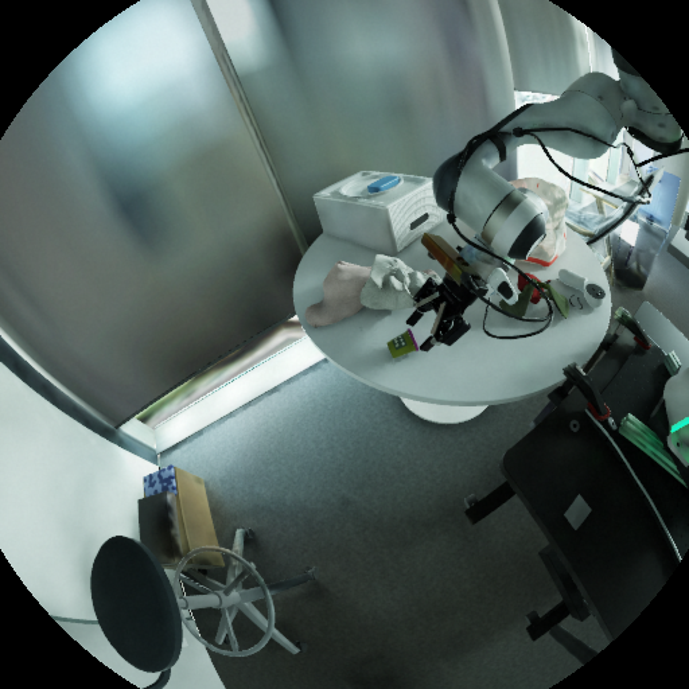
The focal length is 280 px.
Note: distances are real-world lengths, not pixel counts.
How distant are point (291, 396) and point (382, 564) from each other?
3.225 feet

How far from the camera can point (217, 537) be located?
105.2 centimetres

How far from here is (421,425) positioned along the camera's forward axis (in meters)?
1.194

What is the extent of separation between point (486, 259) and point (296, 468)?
3.924 ft

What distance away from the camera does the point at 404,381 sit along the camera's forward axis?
530 millimetres

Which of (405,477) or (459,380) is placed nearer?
(459,380)

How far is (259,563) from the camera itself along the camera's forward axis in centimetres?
94.2

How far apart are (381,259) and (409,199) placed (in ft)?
0.976

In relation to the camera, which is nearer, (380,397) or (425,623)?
(425,623)

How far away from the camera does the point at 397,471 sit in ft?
3.585

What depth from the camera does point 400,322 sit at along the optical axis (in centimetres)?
62.7

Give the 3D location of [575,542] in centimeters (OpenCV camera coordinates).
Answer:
(31.9, 27.4, 21.2)

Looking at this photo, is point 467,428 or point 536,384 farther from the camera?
point 467,428

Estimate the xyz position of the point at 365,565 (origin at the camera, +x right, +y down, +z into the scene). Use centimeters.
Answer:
(8.4, 89.3, 86.2)

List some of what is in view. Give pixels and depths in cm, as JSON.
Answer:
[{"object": "white box", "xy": [380, 221], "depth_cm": 73.8}, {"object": "hand controller", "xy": [595, 292], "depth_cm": 47.1}, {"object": "white container", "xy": [351, 191], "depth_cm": 83.9}, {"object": "pale grey cloth", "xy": [376, 294], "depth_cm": 62.5}, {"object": "green tub", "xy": [399, 342], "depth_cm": 54.0}]

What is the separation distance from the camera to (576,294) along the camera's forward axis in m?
0.531

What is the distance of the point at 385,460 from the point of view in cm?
113.9

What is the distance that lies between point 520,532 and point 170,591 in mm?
1193
